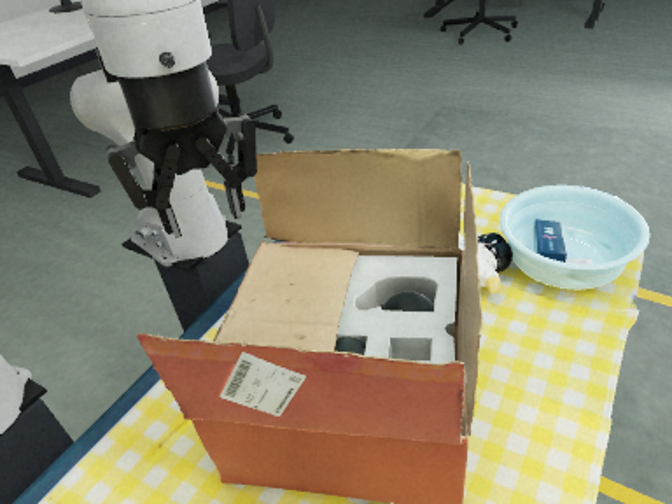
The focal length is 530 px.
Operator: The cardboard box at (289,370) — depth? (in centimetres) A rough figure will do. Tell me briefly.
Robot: The depth of the cardboard box at (289,370) is 50 cm.
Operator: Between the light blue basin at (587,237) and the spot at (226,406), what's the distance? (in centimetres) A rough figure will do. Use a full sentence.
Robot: In the real scene, the light blue basin at (587,237) and the spot at (226,406) are separated by 81 cm, point to point.
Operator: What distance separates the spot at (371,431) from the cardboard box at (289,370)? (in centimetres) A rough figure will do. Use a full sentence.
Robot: Going straight from the spot at (371,431) to the cardboard box at (289,370) covers 13 cm.
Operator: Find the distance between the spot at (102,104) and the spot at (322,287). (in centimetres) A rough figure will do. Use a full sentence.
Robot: The distance of the spot at (102,104) from the spot at (322,287) is about 52 cm.
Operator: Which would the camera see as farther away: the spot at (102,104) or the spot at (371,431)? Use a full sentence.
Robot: Of the two, the spot at (102,104) and the spot at (371,431), the farther is the spot at (102,104).
